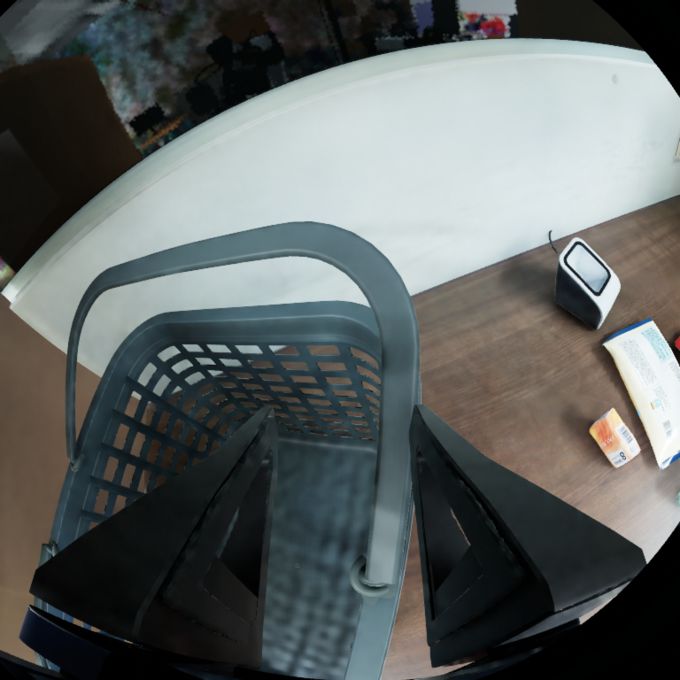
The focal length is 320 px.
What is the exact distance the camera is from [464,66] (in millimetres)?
262

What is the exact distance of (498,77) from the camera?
274 millimetres

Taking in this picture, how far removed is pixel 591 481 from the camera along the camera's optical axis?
0.302m

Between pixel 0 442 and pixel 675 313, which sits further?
pixel 675 313

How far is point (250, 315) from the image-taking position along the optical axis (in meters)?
0.238

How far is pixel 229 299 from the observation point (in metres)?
0.458

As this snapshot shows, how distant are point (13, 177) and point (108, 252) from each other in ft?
0.629

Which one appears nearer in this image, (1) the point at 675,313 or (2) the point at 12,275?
(2) the point at 12,275

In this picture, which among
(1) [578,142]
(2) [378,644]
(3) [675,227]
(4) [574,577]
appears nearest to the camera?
(4) [574,577]

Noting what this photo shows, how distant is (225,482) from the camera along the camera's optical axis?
2.16 inches

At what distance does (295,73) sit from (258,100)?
52 millimetres

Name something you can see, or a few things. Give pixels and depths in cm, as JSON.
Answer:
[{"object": "orange tissue packet", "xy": [612, 437], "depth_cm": 28.7}, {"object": "barcode scanner", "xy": [594, 299], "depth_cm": 37.1}, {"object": "grey plastic basket", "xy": [317, 506], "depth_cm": 37.5}]

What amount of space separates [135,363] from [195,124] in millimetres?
274

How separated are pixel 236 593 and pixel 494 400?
43.1 cm

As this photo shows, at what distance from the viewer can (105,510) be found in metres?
0.228

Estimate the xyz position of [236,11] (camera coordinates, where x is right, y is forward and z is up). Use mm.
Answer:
(-106, 196, 339)

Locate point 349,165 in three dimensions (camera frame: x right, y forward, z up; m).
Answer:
(0.011, 0.345, 0.208)

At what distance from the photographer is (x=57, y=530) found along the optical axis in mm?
176
